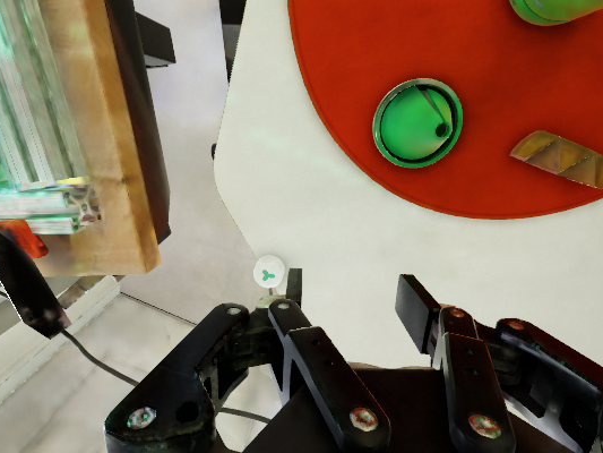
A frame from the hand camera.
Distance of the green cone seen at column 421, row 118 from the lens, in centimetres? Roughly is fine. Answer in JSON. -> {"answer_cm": 22}
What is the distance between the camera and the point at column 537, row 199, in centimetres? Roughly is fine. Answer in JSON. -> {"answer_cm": 28}
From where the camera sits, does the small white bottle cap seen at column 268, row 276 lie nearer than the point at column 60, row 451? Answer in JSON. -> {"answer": true}
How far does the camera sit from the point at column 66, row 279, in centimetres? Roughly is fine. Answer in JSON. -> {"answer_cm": 113}
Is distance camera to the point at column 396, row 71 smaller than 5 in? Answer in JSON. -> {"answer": false}
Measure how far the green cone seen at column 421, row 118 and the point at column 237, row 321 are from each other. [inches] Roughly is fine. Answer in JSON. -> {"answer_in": 7}
